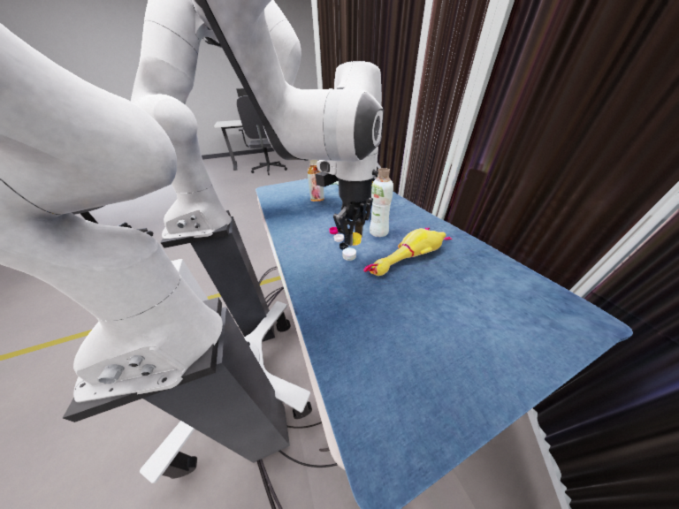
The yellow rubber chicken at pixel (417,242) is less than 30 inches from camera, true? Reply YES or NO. YES
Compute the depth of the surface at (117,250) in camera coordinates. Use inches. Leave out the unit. 10.2
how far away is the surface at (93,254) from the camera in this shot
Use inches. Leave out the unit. 9.6
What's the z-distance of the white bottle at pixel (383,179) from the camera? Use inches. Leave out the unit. 23.7
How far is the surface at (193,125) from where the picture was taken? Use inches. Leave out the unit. 21.5
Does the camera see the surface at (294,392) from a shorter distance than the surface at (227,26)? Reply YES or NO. NO
